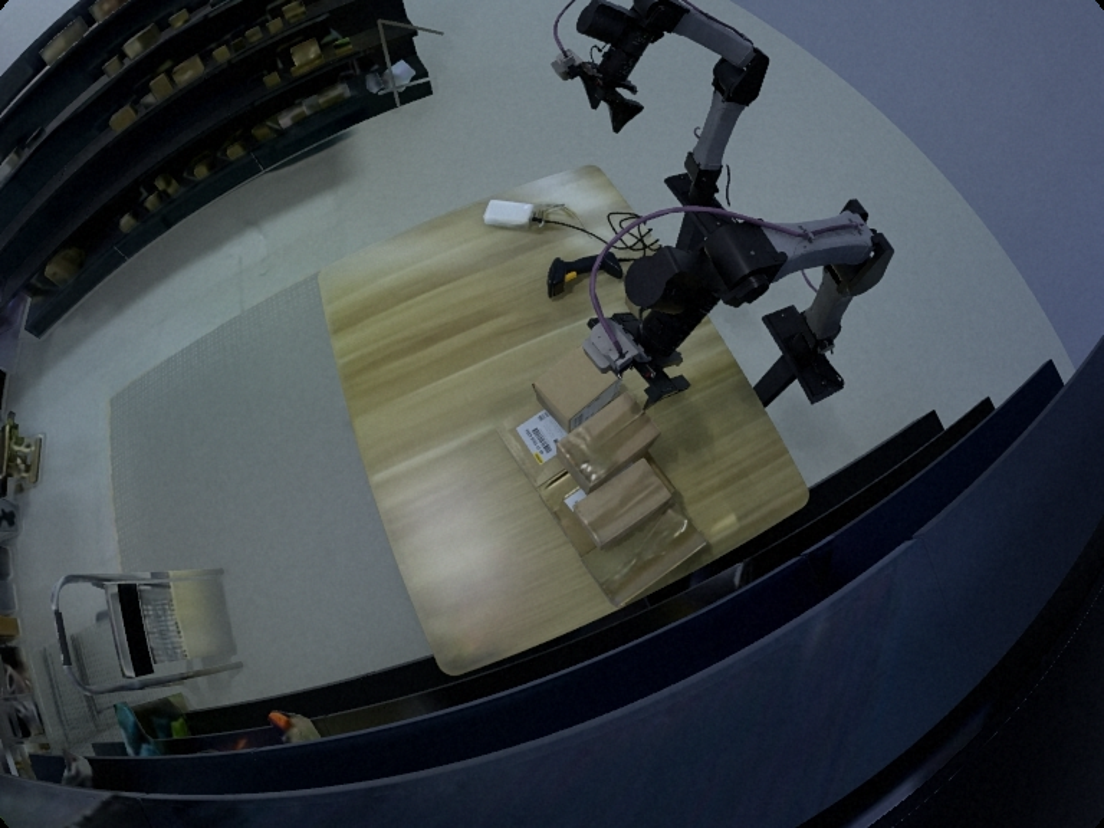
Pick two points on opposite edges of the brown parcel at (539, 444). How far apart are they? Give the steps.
Actual size ≈ 13.0 cm
Edges: (516, 412), (559, 473)
Size in pixels = √((559 - 516)² + (473 - 412)²) = 75 px
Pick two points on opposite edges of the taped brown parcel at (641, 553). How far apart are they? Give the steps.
Actual size ≈ 18.2 cm
Edges: (596, 585), (689, 520)
Size in pixels = √((689 - 596)² + (585 - 520)²) = 113 px
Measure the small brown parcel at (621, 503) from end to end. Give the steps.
Actual size ≈ 13.9 cm
Edges: (585, 529), (659, 477)
Size in pixels = √((659 - 585)² + (529 - 477)²) = 90 px
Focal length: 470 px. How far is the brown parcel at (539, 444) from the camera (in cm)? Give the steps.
Distance from the camera = focal length · actual size / size in pixels = 470 · 13.0 / 75 = 81.5 cm
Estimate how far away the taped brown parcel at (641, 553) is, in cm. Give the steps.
Distance from the camera = focal length · actual size / size in pixels = 470 · 18.2 / 113 = 75.7 cm
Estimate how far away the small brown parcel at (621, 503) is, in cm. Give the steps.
Distance from the camera = focal length · actual size / size in pixels = 470 · 13.9 / 90 = 72.6 cm
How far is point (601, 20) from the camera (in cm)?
56.5
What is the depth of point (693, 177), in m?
0.958
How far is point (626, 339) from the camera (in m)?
0.522
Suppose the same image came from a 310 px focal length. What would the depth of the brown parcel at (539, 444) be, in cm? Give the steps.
Distance from the camera = focal length · actual size / size in pixels = 310 · 13.0 / 75 = 53.7 cm
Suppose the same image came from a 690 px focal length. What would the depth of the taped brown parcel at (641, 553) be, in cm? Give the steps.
Distance from the camera = focal length · actual size / size in pixels = 690 · 18.2 / 113 = 111.1 cm
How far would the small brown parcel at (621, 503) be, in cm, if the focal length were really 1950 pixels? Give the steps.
Distance from the camera = focal length · actual size / size in pixels = 1950 · 13.9 / 90 = 301.2 cm
